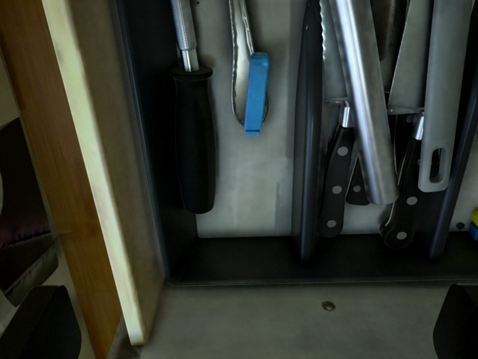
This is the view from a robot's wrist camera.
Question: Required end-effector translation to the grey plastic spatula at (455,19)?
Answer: 4.7 inches to the right / 1.5 inches up / 6.3 inches forward

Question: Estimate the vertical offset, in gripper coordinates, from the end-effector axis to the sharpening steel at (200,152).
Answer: 2.0 inches down

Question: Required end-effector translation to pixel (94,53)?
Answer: 3.0 inches to the left / 1.1 inches up / 4.8 inches forward

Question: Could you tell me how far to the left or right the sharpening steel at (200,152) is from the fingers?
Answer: 1.2 inches to the left

